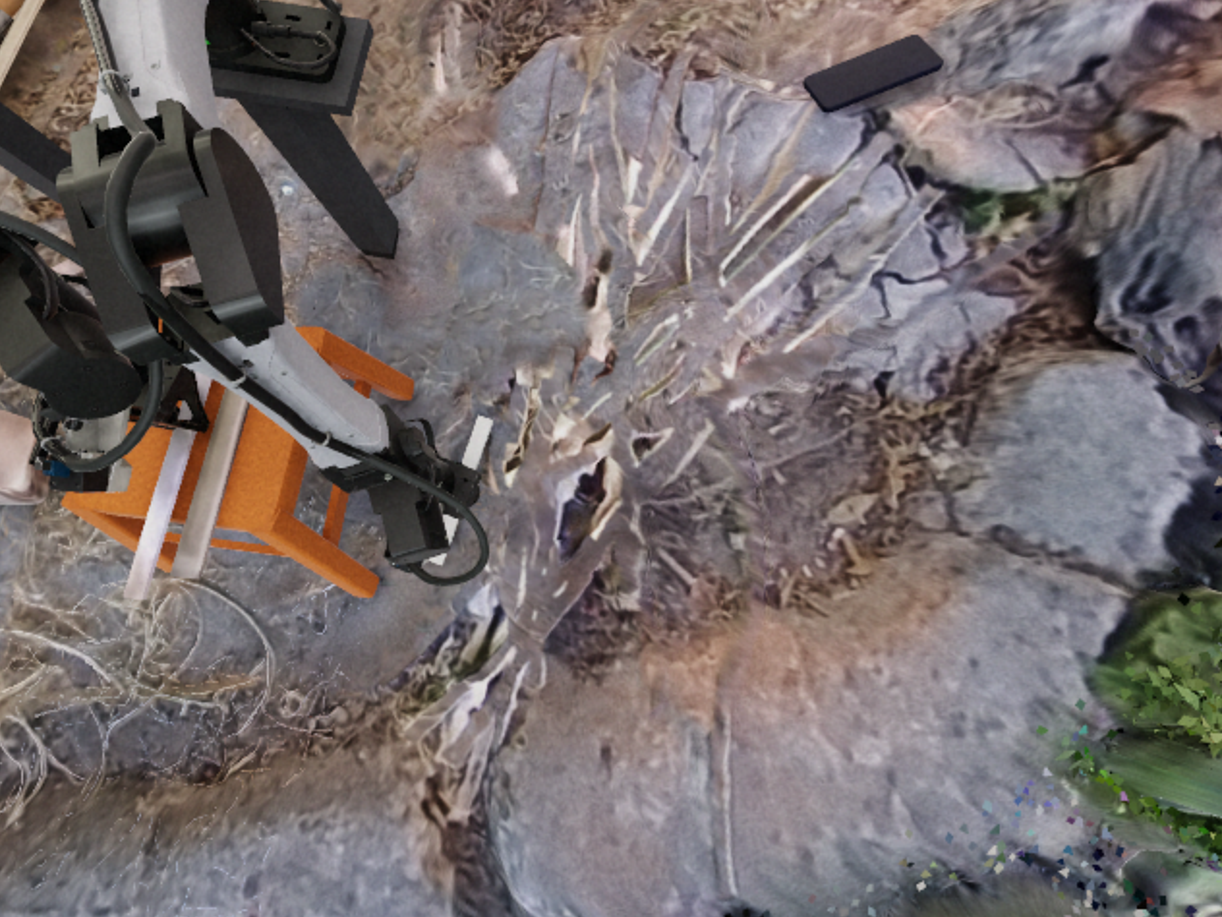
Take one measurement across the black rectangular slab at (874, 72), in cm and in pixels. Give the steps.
True size: about 17.3 cm
Edge pixels: (812, 97), (933, 49)
Apparent size = sqrt((933 - 812)^2 + (97 - 49)^2) = 130 px
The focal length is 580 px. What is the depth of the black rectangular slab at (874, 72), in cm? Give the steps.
Depth = focal length * true size / apparent size = 580 * 17.3 / 130 = 77.2 cm
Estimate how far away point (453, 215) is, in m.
0.845
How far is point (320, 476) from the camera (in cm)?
84.7
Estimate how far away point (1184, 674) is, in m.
0.678
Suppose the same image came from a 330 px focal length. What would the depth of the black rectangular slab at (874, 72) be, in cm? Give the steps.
Depth = focal length * true size / apparent size = 330 * 17.3 / 130 = 43.9 cm
